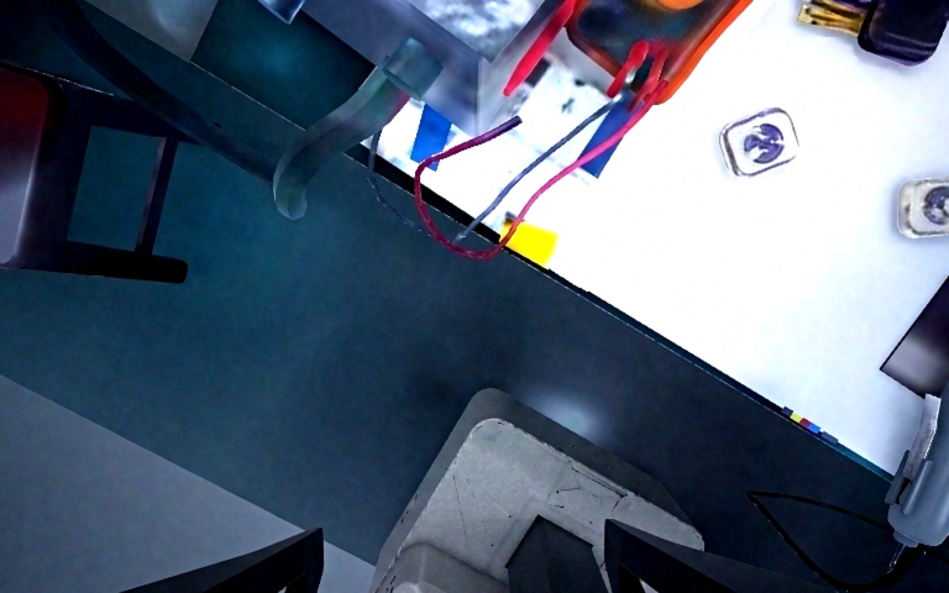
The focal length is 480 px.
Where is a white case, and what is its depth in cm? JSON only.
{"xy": [765, 142], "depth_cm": 31.5}
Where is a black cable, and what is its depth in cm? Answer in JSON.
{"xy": [900, 570], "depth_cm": 34.6}
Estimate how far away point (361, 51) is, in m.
0.31
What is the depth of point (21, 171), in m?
0.70
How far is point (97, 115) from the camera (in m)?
0.76
